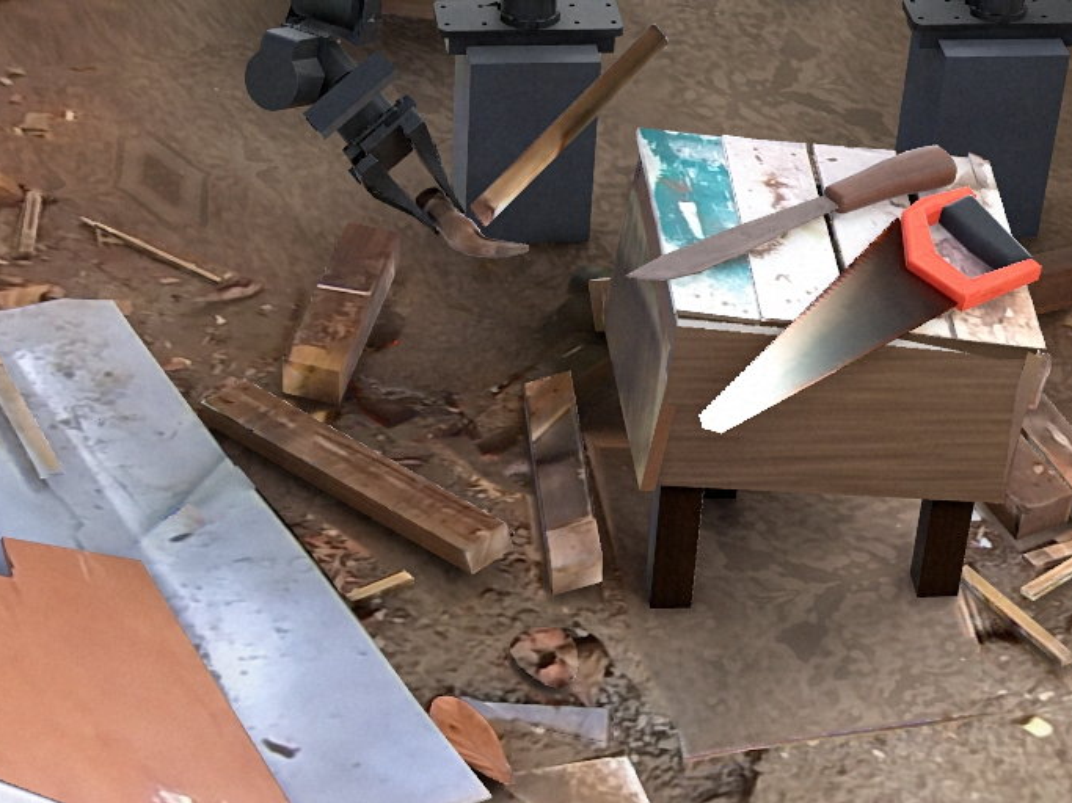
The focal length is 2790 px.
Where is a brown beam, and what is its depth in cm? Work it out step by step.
Position in the image: (355, 278)
Opposite edges: (310, 299), (371, 326)
Apparent size = sqrt((371 - 310)^2 + (326 - 299)^2) = 67 px
Physical size: about 7.2 cm
Distance = focal length * physical size / apparent size = 2790 * 7.2 / 67 = 299.8 cm
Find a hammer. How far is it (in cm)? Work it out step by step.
Position in the image: (546, 154)
Opposite edges: (477, 217), (662, 32)
Apparent size = sqrt((662 - 477)^2 + (217 - 32)^2) = 262 px
Physical size: about 25.1 cm
Distance = focal length * physical size / apparent size = 2790 * 25.1 / 262 = 267.3 cm
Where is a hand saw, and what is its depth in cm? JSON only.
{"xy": [914, 289], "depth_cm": 246.4}
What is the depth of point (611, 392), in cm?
289.4
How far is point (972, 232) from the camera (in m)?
2.523
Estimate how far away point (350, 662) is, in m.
2.479
